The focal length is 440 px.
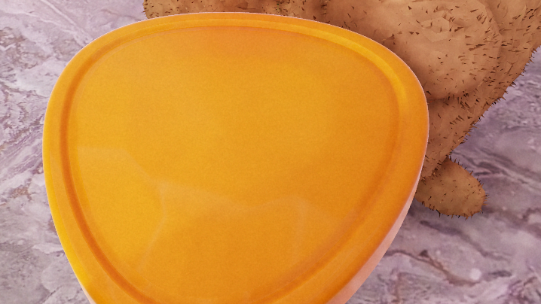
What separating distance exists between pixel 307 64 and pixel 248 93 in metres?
0.018

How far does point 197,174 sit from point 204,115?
0.65 inches

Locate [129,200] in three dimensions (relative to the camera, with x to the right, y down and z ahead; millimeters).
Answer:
(-30, 10, 90)

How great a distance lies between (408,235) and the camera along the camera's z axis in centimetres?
20.0

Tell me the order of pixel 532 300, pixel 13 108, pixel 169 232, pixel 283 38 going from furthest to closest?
pixel 13 108, pixel 532 300, pixel 283 38, pixel 169 232

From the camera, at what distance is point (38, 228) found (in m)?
0.197

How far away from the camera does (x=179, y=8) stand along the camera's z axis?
20.5 centimetres

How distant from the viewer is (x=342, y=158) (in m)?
0.098

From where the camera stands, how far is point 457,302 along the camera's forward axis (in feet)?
0.603

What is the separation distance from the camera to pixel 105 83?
110 millimetres

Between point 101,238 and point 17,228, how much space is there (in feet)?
0.461

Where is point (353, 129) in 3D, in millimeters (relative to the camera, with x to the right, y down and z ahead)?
(19, -5, 103)

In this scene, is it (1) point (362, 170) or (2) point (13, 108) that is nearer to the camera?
(1) point (362, 170)

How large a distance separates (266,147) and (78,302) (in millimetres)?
131

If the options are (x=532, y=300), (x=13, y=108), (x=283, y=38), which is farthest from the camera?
(x=13, y=108)

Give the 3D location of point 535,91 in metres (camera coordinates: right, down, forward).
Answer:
(0.142, -0.032, 0.252)

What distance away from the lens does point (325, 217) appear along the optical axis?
90mm

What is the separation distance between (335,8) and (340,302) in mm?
93

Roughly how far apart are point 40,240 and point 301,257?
15.8 centimetres

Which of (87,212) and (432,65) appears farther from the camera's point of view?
(432,65)

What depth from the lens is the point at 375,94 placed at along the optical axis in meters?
0.110

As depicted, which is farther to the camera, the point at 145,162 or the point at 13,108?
the point at 13,108

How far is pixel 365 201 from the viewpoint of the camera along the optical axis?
93mm
